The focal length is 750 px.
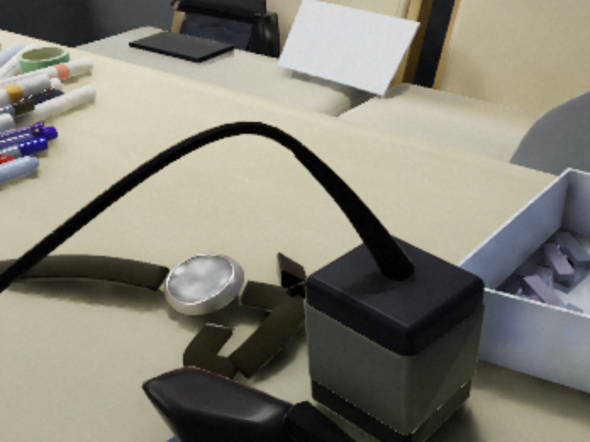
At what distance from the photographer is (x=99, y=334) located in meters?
0.356

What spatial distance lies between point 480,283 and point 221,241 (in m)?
0.191

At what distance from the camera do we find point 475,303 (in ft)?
0.877

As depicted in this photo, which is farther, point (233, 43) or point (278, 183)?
point (233, 43)

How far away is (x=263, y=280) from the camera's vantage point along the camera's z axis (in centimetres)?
38.9

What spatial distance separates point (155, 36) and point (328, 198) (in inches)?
59.78

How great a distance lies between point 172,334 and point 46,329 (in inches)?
2.41

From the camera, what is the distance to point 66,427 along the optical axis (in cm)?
30.3

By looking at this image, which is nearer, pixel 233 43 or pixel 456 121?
pixel 456 121

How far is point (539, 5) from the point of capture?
58.20 inches

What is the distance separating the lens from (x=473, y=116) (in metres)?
1.388

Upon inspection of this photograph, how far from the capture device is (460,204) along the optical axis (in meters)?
0.449

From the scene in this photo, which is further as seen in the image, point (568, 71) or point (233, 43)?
point (233, 43)

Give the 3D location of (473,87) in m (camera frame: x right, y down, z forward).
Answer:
(0.371, -0.275, 1.571)

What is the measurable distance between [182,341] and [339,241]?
0.114 m

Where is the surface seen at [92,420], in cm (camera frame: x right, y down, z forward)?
(-8.3, 8.2, 30.6)

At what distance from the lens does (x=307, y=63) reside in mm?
1598
